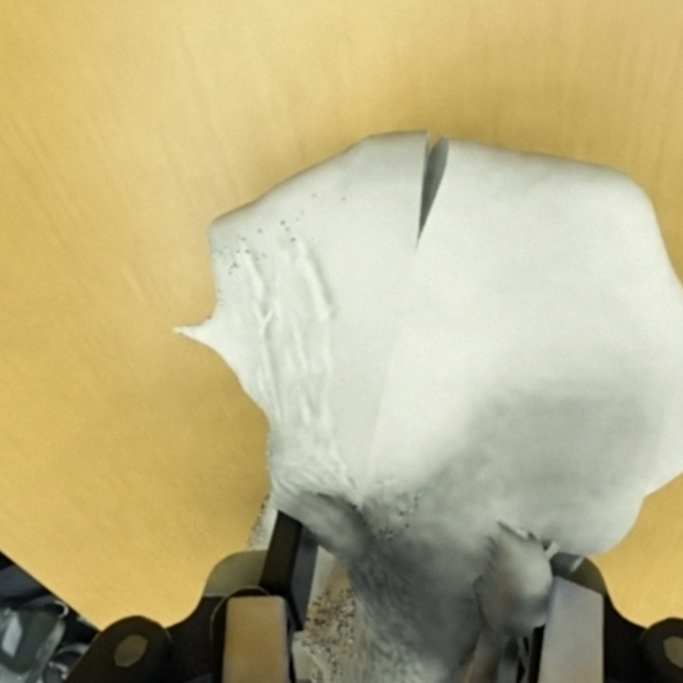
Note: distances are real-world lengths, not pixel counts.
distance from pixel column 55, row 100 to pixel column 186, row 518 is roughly 208 millimetres
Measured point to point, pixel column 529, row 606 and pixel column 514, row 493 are 20 millimetres apart.
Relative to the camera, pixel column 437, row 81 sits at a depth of 135 millimetres.
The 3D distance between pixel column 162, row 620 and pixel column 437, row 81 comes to 394 millimetres.
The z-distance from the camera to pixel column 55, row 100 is 156 millimetres.
